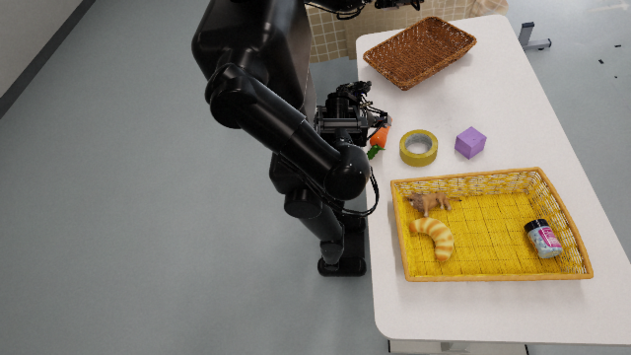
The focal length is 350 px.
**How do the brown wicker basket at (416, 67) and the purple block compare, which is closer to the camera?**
purple block

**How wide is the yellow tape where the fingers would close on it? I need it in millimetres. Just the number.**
108

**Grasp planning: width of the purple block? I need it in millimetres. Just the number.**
82

